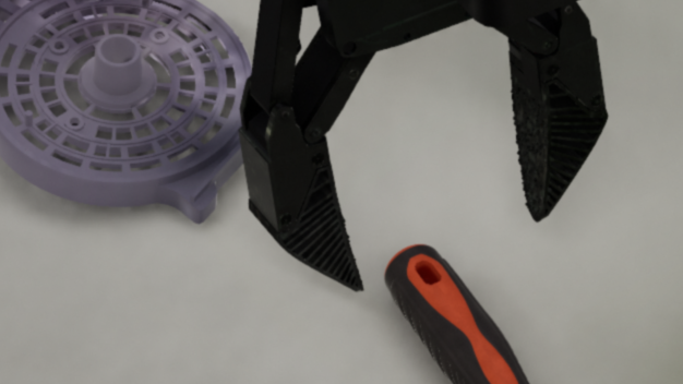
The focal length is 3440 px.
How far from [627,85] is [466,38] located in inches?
2.93

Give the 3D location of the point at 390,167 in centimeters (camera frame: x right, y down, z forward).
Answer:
(2.0, -1.0, 141.5)

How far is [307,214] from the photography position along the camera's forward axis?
1.25 metres

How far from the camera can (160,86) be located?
142.9 cm

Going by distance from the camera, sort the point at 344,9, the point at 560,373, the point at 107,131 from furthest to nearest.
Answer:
the point at 107,131 > the point at 560,373 > the point at 344,9

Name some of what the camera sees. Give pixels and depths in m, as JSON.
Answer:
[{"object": "purple-grey motor grille", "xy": [109, 75], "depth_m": 1.413}]

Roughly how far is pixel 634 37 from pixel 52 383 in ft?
0.99

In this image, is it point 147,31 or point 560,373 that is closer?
point 560,373

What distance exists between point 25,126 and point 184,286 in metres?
0.10

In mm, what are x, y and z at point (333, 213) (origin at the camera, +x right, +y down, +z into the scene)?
(-3, 8, 1257)

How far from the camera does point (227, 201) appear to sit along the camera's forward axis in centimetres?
140.6

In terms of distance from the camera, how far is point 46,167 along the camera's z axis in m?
1.40

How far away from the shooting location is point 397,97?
4.735 feet

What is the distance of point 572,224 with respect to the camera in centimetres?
138.7

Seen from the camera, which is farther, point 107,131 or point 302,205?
point 107,131

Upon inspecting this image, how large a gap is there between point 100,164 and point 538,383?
0.680 feet

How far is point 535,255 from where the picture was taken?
1.38 metres

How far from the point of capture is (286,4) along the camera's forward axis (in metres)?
1.21
